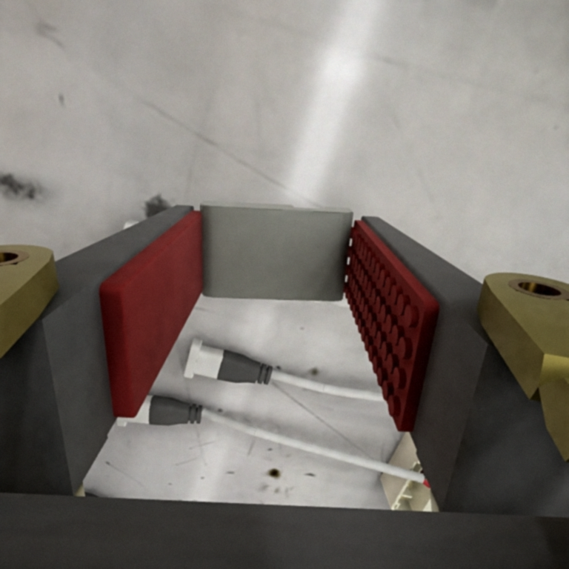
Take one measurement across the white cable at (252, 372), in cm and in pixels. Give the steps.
True size ≈ 7.7 cm
Opposite edges: (188, 357), (351, 397)
Apparent size = √((351 − 188)² + (397 − 357)²) = 168 px
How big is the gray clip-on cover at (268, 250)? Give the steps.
True size ≈ 3.8 cm
Opposite edges: (202, 248), (347, 254)
Apparent size = √((347 − 202)² + (254 − 248)²) = 145 px
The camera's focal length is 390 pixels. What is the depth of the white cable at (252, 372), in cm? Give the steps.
Depth = focal length × true size / apparent size = 390 × 7.7 / 168 = 17.9 cm
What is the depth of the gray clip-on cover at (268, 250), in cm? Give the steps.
Depth = focal length × true size / apparent size = 390 × 3.8 / 145 = 10.2 cm
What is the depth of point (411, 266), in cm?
6.4
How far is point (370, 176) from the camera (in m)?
0.16
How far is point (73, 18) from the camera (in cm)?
13.4
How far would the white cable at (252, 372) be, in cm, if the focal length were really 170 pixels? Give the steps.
Depth = focal length × true size / apparent size = 170 × 7.7 / 168 = 7.8 cm
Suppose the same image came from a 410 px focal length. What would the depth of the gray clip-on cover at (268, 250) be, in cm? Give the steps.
Depth = focal length × true size / apparent size = 410 × 3.8 / 145 = 10.7 cm
